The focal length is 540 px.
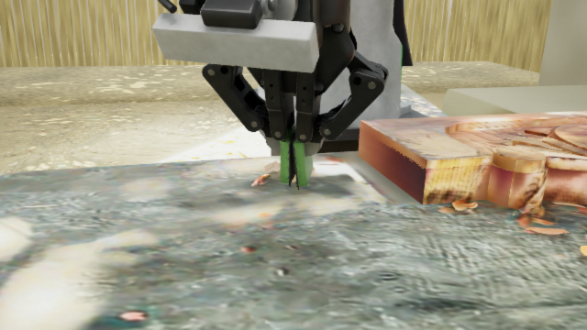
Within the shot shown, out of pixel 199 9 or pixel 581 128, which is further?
pixel 581 128

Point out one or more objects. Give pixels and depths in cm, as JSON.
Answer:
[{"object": "carved brown wooden panel", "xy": [551, 160], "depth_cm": 40.1}]

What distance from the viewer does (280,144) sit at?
39.8 cm

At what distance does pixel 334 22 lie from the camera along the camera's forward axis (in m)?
0.330

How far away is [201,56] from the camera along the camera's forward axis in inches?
10.63

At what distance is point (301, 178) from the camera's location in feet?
1.337

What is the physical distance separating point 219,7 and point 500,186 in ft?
0.831

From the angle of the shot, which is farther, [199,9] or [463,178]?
[463,178]

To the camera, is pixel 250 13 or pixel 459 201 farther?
pixel 459 201

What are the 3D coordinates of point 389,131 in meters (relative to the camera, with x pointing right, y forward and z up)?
(0.082, 0.460, 0.029)

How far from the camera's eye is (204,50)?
0.266m

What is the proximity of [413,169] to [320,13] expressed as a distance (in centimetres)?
14.8

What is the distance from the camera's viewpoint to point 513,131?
497mm

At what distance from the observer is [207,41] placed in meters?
0.261

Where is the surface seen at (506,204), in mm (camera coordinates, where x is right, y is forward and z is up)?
(157, 396, -29)

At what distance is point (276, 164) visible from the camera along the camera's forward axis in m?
0.463

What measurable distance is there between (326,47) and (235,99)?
0.077 meters

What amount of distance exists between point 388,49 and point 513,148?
215mm
